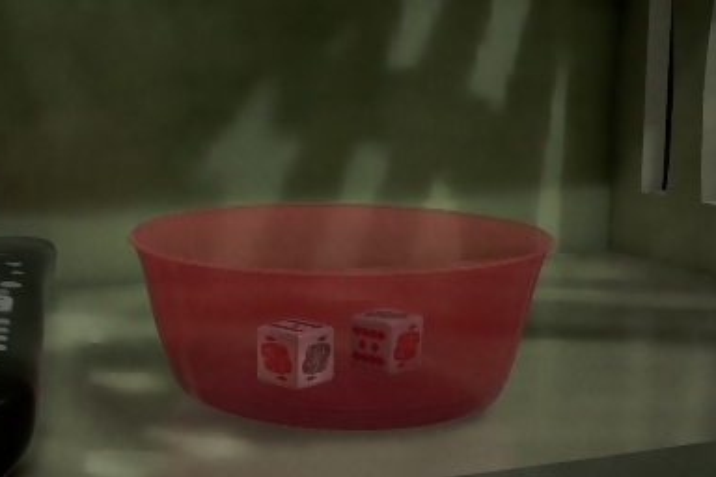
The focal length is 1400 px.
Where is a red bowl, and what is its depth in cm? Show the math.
Pixel: (448, 321)
Opposite edges: (152, 316), (525, 316)
Size in the image = 525 − 152 = 373 px
Actual size ≈ 9.9 cm
Depth = focal length × actual size ÷ size in the image = 1400 × 9.9 ÷ 373 = 37.2 cm
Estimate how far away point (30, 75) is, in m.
0.53
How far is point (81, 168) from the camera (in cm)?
54.3
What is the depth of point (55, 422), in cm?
37.5
